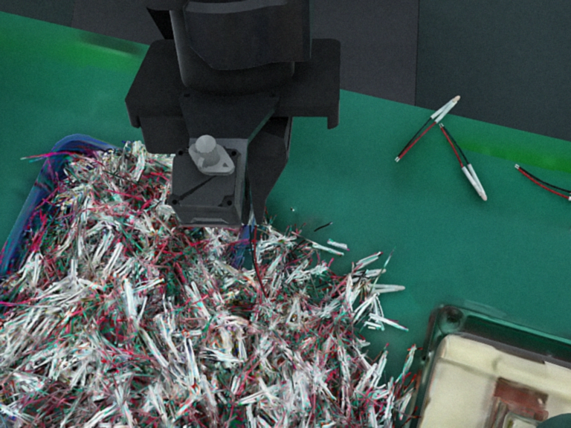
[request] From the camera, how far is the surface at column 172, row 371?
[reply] 400 millimetres
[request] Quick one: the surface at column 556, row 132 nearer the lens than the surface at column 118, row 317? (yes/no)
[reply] no
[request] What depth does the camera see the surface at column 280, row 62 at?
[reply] 296 millimetres
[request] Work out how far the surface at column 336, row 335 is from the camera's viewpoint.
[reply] 419 millimetres
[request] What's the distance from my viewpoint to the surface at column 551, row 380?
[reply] 376 millimetres
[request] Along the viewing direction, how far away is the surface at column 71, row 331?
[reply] 408 millimetres
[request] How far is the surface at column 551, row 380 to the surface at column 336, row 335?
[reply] 132 millimetres
